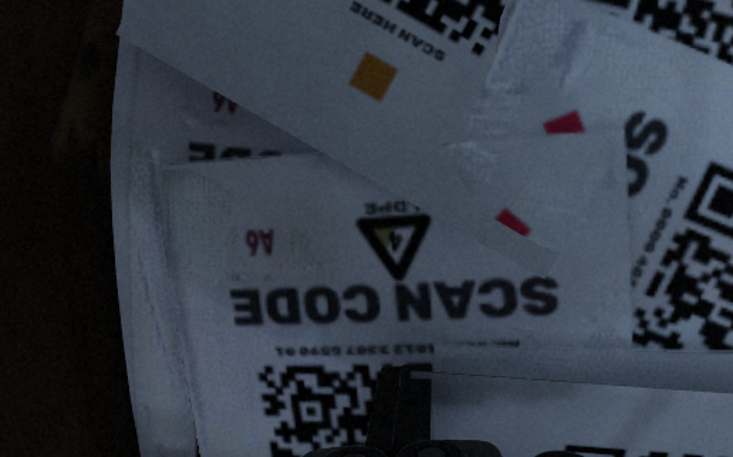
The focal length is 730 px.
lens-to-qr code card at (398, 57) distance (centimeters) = 15.1
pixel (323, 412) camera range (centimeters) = 17.3
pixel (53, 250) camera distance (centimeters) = 17.1
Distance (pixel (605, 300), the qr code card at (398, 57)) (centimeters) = 6.7
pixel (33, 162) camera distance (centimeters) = 16.5
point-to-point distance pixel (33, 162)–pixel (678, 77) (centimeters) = 13.7
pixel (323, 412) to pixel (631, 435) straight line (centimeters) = 6.9
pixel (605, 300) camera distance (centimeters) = 15.2
